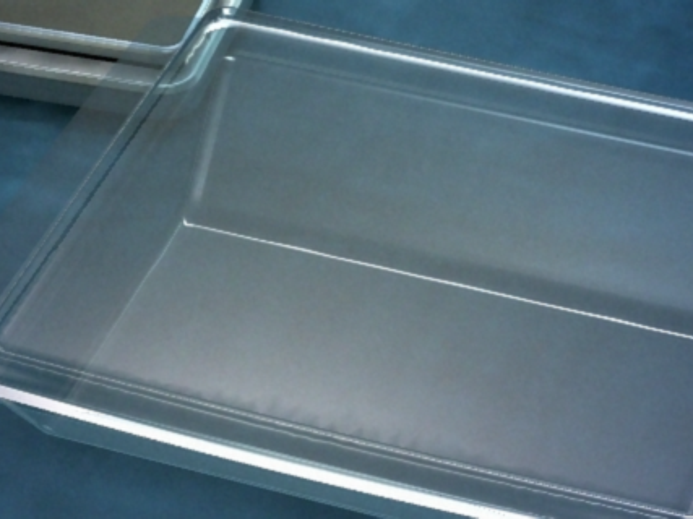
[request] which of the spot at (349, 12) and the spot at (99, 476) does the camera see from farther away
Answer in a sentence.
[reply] The spot at (349, 12) is deeper.
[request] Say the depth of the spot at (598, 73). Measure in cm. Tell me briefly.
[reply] Maybe 63.0 cm.
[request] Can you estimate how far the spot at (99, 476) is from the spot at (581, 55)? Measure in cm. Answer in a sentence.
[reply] It's about 16.0 cm.
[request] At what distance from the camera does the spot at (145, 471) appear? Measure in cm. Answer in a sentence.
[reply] That's 53.9 cm.
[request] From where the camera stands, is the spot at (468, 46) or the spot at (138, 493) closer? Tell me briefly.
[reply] The spot at (138, 493), I think.
